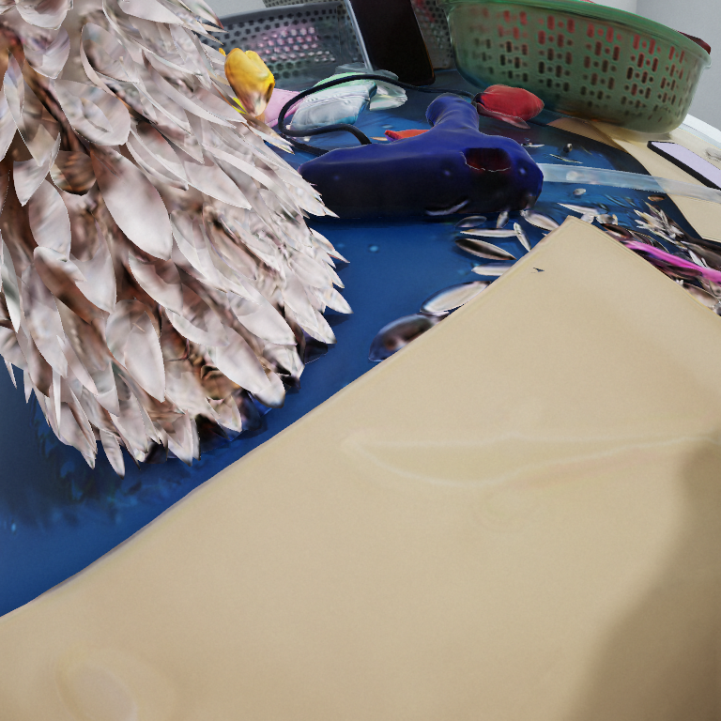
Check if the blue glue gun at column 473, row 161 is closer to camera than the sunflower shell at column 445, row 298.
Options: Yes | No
No
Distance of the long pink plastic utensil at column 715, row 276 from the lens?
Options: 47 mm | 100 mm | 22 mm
100 mm
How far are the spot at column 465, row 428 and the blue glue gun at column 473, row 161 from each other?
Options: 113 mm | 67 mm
113 mm
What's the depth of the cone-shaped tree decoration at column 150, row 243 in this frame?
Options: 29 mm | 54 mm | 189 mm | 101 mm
54 mm
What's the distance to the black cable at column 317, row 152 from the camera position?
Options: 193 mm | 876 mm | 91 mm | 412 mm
193 mm
